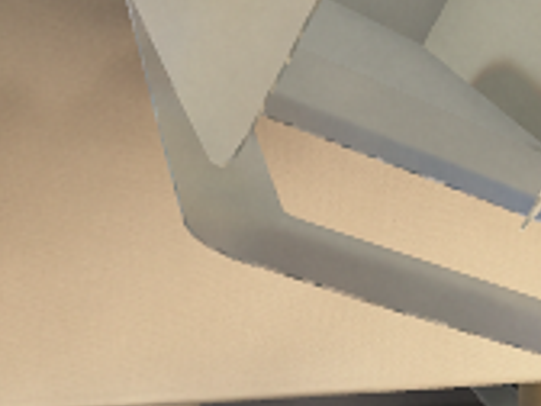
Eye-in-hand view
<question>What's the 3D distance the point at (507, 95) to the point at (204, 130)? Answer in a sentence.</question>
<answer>They're about 16.3 cm apart.</answer>
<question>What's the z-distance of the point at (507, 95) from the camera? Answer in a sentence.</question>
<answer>It's 30.3 cm away.</answer>
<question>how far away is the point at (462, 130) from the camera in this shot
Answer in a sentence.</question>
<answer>Its depth is about 24.6 cm.</answer>
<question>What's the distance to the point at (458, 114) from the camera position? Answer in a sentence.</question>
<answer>The camera is 25.9 cm from the point at (458, 114).</answer>
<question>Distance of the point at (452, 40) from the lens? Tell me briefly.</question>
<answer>34.2 cm or so.</answer>
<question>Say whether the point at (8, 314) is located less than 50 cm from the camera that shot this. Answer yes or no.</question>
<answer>yes</answer>
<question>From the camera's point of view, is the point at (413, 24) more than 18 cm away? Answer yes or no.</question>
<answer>yes</answer>
